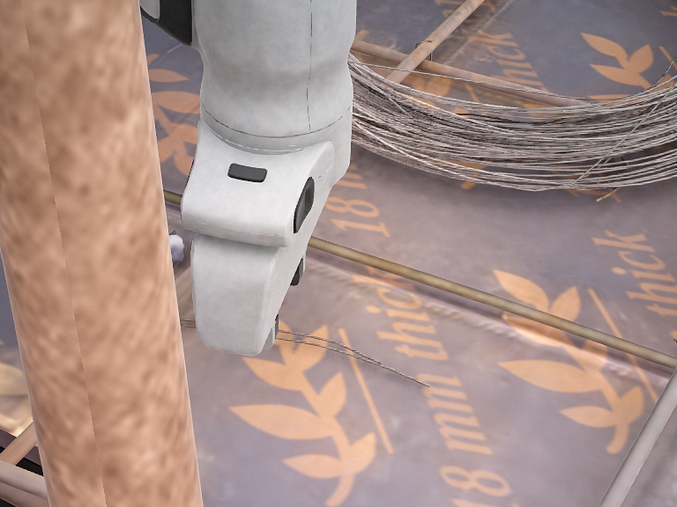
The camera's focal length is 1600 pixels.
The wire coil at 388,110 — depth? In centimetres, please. 117.0 cm
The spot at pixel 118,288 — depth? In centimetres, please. 45.2 cm
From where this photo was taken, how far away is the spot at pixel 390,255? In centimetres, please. 111.9 cm
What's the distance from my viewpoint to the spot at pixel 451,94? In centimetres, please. 127.9 cm
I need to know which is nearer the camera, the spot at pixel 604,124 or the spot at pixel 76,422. The spot at pixel 76,422
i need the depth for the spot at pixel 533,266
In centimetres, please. 111.6 cm
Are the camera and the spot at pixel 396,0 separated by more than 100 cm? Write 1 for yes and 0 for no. 1
